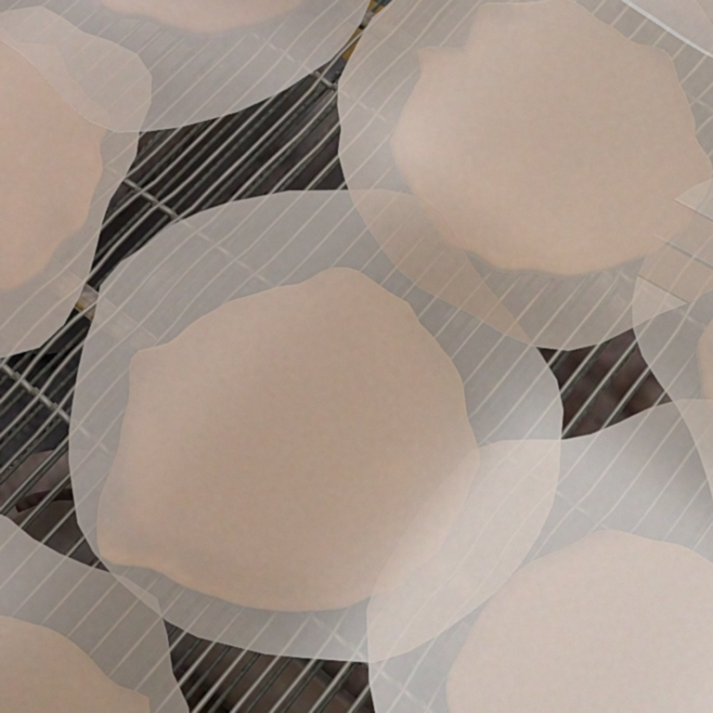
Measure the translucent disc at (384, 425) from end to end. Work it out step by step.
Physical size ~ 12.8 cm
Endpoints: (72, 405), (561, 437)
Size in the image = sqrt((561 - 72)**2 + (437 - 405)**2) = 490 px
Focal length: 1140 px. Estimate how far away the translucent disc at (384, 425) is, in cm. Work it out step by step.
Distance from the camera = focal length * physical size / size in the image = 1140 * 12.8 / 490 = 29.8 cm
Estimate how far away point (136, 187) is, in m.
0.339
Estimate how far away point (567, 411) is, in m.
0.639
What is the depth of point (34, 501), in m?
0.469
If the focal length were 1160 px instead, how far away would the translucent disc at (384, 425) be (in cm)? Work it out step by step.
Distance from the camera = focal length * physical size / size in the image = 1160 * 12.8 / 490 = 30.3 cm
